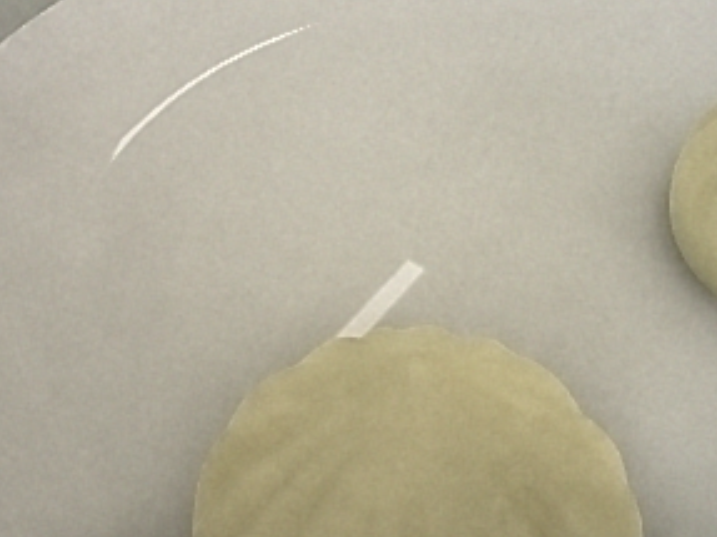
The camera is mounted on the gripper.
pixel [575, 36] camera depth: 26.0 cm
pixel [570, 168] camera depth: 21.5 cm
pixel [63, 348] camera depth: 18.3 cm
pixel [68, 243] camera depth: 20.5 cm
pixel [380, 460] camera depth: 10.4 cm
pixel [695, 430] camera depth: 15.9 cm
